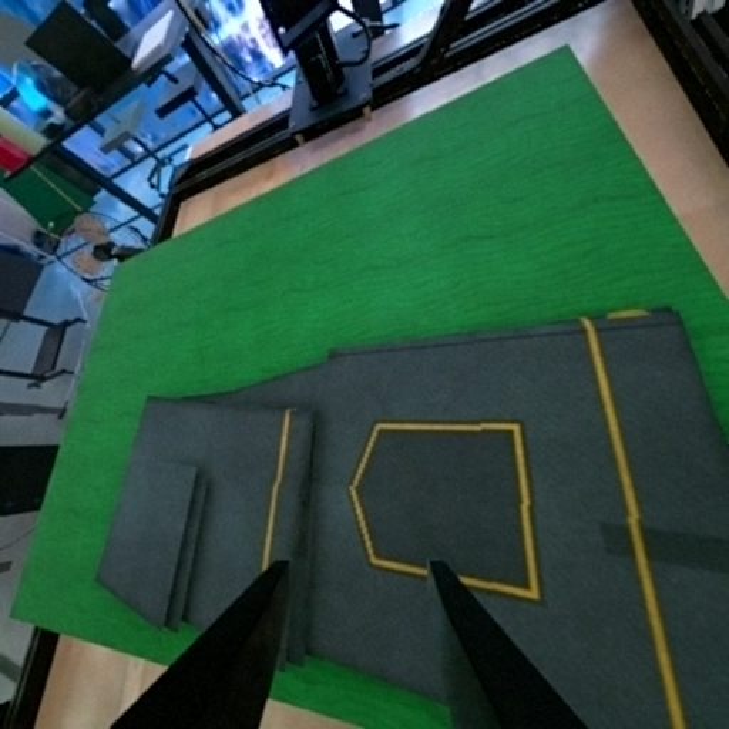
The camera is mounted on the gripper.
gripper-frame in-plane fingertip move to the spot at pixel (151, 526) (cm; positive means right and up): (-13, -5)
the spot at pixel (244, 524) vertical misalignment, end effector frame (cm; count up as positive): -4
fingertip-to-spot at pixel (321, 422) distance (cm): 8
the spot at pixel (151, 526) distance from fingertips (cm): 16
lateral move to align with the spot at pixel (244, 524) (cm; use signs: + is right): -6
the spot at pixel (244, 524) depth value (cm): 13
